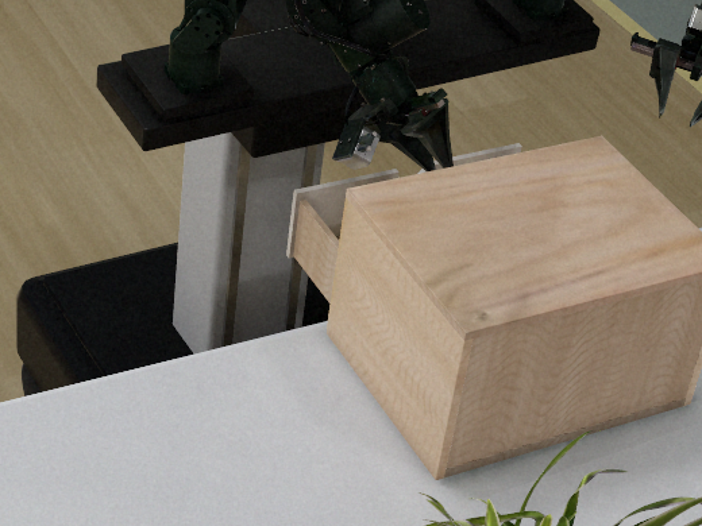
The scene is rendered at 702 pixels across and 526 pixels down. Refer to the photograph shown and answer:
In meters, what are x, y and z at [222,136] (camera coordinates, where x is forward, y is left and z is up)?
(2.447, 0.182, 0.178)

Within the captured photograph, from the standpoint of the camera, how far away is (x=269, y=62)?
2161 mm

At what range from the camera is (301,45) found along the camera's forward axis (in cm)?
220.0

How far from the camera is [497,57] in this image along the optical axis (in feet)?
7.392

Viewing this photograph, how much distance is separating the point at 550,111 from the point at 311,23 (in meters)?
2.045

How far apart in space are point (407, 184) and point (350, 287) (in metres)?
0.134

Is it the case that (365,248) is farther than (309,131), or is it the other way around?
(309,131)

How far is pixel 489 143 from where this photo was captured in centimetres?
379.2

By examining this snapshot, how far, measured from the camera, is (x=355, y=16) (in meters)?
1.946

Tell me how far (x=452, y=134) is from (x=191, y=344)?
1.246 m

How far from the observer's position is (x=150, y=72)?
6.786 ft

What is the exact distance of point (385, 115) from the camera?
6.565 ft

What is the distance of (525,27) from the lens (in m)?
2.252

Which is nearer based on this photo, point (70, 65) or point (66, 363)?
point (66, 363)

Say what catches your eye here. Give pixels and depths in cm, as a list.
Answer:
- wooden drawer cabinet (623, 317): 185.1 cm

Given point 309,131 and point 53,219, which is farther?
point 53,219

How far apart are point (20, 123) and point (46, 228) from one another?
0.370 meters

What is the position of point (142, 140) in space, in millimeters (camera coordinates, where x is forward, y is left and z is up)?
(2038, 245, 143)
